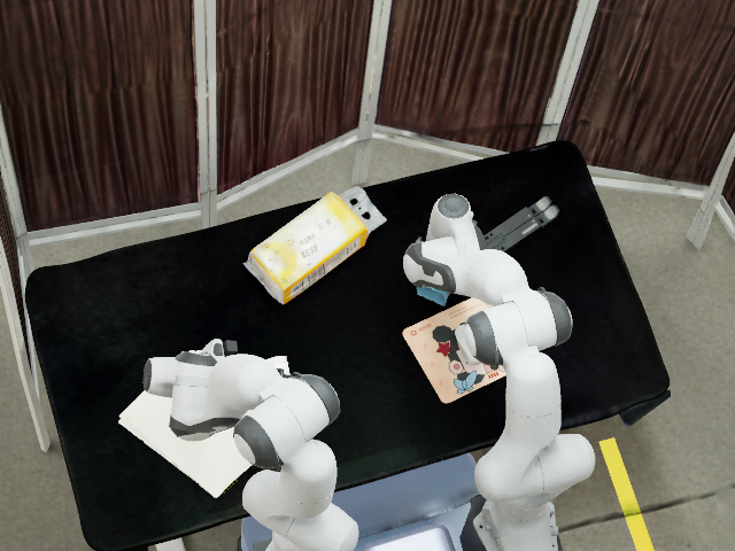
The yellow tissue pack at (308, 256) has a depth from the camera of 4.38 m.
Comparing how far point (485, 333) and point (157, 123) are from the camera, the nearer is point (485, 333).
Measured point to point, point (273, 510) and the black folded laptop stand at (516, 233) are 1.10 m apart.
